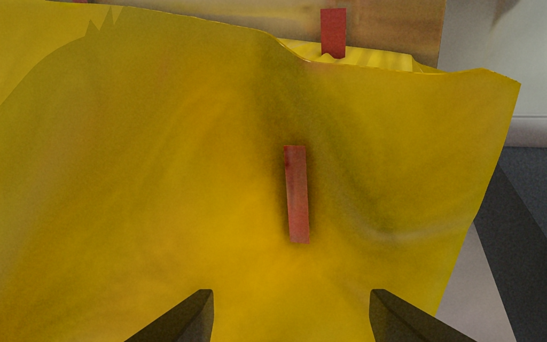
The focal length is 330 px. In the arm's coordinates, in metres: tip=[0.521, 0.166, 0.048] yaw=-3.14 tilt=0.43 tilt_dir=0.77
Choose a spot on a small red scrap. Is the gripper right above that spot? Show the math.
Small red scrap: pixel (331, 30)
Where the gripper would land: (327, 201)
Error right in the picture ≈ -0.005 m
Error up in the picture ≈ 0.074 m
Picture right, in the arm's axes = (cos(yaw), sin(yaw)) = (cos(-3.14), sin(-3.14)) = (-1.000, -0.002)
Picture up, in the arm's axes = (-sin(yaw), cos(yaw)) = (0.002, -1.000)
Move = error right × picture right + error up × picture up = -0.005 × (-1.000, -0.002) + 0.074 × (0.002, -1.000) = (0.005, -0.074) m
New position = tip + move = (0.521, 0.166) + (0.005, -0.074) = (0.526, 0.092) m
Length of the move = √(0.005² + (-0.074)²) = 0.074 m
Lined up (within 0.02 m)? 0.074 ≥ 0.02, so no
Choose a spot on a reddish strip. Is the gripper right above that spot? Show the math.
Reddish strip: pixel (292, 188)
Where the gripper would land: (327, 201)
Error right in the picture ≈ -0.015 m
Error up in the picture ≈ 0.007 m
Picture right, in the arm's axes = (cos(yaw), sin(yaw)) = (cos(-3.14), sin(-3.14)) = (-1.000, -0.002)
Picture up, in the arm's axes = (-sin(yaw), cos(yaw)) = (0.002, -1.000)
Move = error right × picture right + error up × picture up = -0.015 × (-1.000, -0.002) + 0.007 × (0.002, -1.000) = (0.015, -0.007) m
New position = tip + move = (0.521, 0.166) + (0.015, -0.007) = (0.536, 0.159) m
Length of the move = √(0.015² + (-0.007)²) = 0.017 m
Lined up (within 0.02 m)? 0.017 < 0.02, so yes
